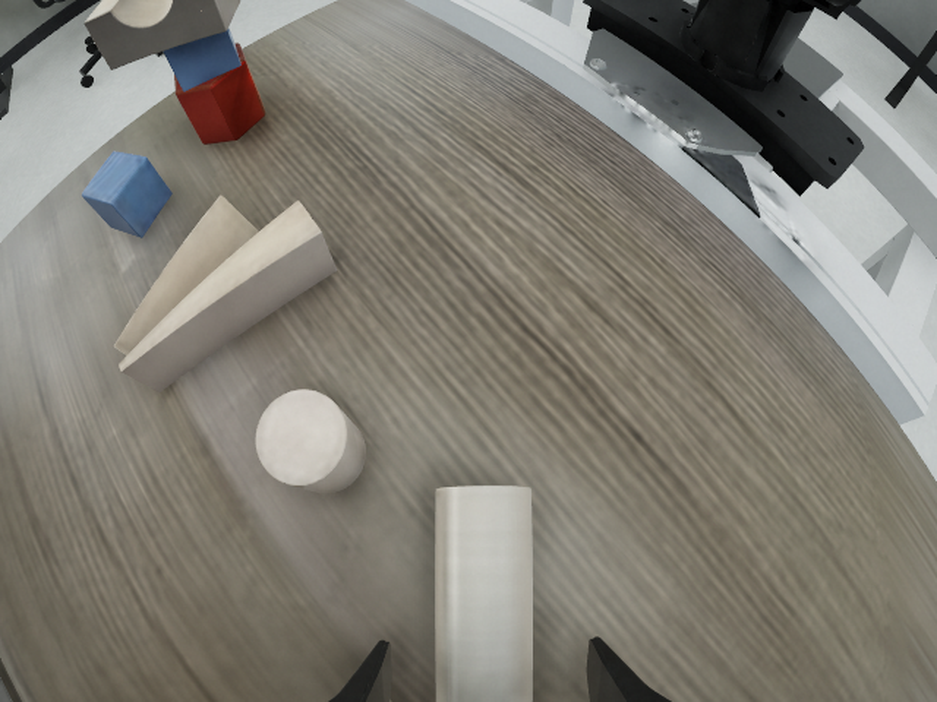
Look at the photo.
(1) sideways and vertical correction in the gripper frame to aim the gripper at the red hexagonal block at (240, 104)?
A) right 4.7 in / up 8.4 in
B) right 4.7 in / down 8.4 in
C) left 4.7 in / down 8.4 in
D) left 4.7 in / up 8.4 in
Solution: D
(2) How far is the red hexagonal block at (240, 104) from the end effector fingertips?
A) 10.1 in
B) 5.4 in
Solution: A
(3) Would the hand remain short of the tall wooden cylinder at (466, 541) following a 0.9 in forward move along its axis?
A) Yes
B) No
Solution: B
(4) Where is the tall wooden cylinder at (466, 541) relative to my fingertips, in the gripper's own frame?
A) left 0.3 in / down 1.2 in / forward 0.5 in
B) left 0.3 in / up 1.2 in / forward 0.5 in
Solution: B
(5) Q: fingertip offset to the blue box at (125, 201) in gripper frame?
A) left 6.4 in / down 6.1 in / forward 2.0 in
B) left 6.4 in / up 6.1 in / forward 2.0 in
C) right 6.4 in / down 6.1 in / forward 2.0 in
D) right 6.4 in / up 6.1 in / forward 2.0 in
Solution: B
